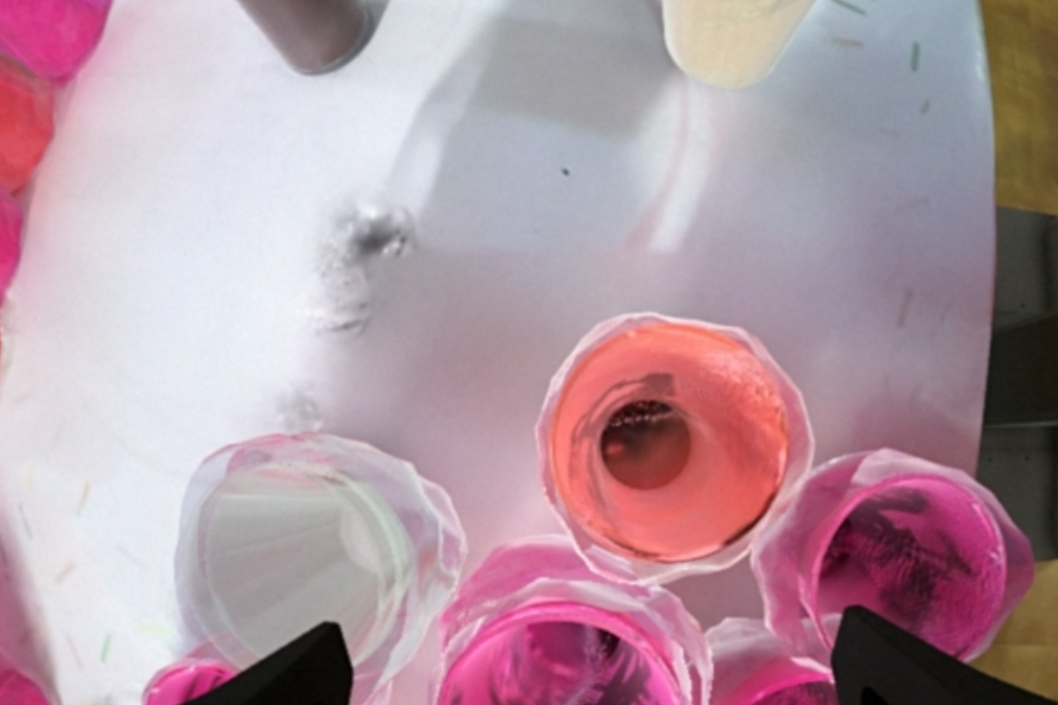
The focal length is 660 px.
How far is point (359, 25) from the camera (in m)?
0.334
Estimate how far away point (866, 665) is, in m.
0.090
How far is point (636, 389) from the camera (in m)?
0.287
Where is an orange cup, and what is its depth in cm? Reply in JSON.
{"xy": [700, 457], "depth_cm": 28.8}
